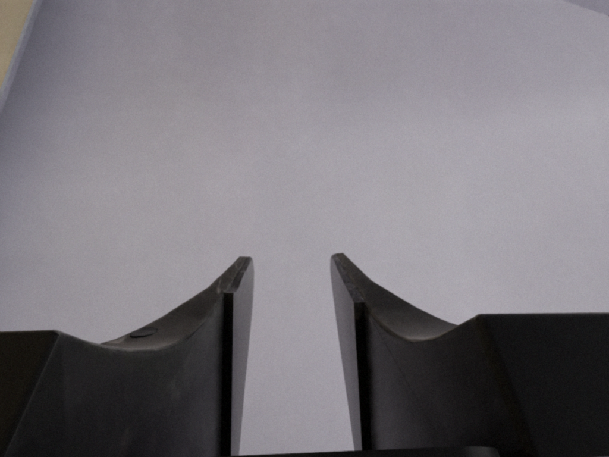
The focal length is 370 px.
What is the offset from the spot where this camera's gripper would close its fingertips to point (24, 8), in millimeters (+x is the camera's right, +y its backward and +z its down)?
(-241, -179, -202)

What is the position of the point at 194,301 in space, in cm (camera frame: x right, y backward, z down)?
(-2.9, -9.9, 2.0)

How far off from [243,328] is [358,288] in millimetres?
44

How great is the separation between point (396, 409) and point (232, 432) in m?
0.057

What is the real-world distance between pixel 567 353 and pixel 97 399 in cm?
5.0

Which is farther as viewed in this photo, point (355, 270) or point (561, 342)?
point (355, 270)

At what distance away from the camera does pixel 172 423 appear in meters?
0.066

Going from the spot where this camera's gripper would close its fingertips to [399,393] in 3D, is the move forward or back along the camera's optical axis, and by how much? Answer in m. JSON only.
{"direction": "back", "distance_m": 0.079}

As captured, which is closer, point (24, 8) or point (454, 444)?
point (454, 444)

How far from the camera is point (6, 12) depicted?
0.303 m

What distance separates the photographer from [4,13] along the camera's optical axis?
30.0 cm

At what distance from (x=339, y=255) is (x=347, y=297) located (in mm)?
40

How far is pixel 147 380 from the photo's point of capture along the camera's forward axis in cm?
5.5

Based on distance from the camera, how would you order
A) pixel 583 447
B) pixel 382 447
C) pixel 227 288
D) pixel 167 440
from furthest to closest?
pixel 227 288 → pixel 382 447 → pixel 167 440 → pixel 583 447

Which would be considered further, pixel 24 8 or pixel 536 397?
pixel 24 8

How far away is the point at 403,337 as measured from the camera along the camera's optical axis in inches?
2.51

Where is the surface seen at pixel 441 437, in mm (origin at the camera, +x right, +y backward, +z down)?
(18, -48, 27)

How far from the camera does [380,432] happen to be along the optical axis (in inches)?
3.38

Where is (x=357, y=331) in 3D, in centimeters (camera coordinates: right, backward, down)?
(1.4, -9.5, 2.6)

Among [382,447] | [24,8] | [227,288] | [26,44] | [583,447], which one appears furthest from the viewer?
[26,44]

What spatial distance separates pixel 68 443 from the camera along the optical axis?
37 millimetres

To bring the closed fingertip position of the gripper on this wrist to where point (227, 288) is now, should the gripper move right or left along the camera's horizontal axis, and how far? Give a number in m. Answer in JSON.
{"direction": "left", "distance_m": 0.019}

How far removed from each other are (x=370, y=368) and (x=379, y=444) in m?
0.017

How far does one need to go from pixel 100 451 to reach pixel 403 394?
0.152 ft

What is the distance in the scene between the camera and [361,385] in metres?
0.097

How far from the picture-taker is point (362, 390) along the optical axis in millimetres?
97

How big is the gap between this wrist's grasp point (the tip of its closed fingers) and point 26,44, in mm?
410
